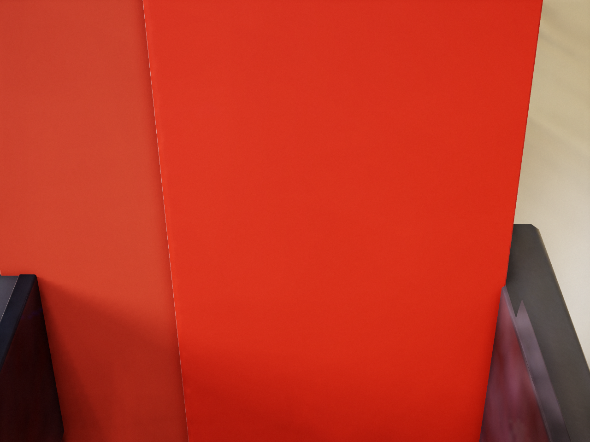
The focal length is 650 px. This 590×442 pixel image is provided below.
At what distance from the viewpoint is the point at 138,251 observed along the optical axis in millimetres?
74

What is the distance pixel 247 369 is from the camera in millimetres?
78

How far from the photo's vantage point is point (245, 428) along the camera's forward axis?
82mm

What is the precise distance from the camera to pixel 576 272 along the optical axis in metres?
0.148

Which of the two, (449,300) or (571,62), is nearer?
(449,300)

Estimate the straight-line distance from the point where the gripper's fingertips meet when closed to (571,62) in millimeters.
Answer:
98

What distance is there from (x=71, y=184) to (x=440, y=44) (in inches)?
1.63

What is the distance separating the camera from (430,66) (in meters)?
0.064

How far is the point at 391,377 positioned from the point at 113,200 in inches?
1.54

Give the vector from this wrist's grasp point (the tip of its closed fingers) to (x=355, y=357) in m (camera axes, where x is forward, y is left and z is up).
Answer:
(-0.013, -0.010, -0.010)

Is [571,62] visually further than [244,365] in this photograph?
Yes

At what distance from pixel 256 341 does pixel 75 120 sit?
0.032 metres

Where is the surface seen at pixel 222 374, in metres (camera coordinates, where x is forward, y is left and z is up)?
(0.078, 0.009, -0.019)

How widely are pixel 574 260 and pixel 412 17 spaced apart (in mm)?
106

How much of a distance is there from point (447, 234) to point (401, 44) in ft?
0.070

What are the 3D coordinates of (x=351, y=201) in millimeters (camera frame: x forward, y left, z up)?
(69, -6, 2)

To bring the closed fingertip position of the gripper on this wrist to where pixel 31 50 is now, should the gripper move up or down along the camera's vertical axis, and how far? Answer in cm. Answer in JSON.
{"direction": "up", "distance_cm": 2.3}

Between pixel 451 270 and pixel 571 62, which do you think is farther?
pixel 571 62

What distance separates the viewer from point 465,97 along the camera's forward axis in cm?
6.5

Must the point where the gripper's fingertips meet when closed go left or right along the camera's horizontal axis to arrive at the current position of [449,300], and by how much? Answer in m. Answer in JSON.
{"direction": "right", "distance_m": 0.021}

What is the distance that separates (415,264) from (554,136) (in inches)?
3.73

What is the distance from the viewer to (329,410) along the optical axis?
0.081 metres

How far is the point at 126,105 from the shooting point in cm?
6.7

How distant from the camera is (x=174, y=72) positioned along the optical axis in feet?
0.209

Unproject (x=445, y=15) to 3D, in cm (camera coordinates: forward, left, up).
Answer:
(6.2, -1.4, 2.0)
